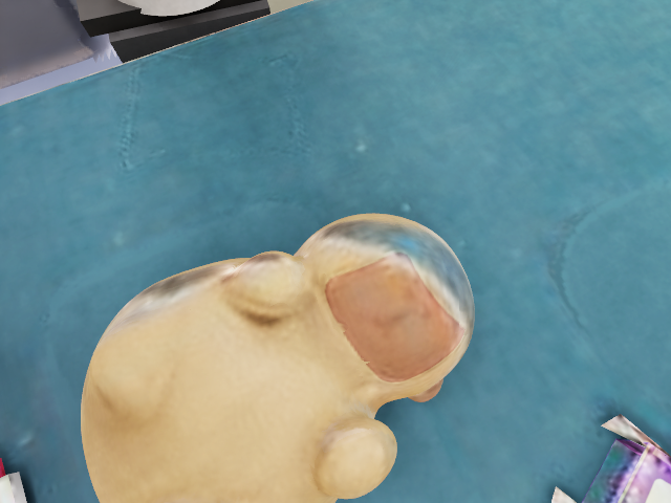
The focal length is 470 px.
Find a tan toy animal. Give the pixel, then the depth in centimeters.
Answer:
(297,331), 22.5 centimeters

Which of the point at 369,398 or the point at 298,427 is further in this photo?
the point at 369,398

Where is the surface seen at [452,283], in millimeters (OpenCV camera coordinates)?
(57, 16, 228)

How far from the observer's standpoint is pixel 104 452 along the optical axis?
209 millimetres

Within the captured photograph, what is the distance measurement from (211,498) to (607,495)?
0.252m

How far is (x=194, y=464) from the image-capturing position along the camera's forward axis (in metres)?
0.198

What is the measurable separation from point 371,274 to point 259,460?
3.74 inches

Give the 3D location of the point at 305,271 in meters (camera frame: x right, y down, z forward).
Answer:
(-0.015, 0.010, 0.234)

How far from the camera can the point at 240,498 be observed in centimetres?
19.8

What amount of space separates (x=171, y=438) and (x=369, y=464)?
8.5 cm

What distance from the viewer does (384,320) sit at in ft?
0.696

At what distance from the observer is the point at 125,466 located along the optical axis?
8.03 inches

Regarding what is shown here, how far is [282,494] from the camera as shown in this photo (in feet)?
0.673

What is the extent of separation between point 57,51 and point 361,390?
55.1 centimetres

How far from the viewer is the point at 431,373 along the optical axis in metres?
0.232

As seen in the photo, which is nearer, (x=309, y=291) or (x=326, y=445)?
(x=326, y=445)

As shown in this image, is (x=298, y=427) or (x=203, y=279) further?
(x=203, y=279)

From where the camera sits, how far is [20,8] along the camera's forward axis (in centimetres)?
48.4
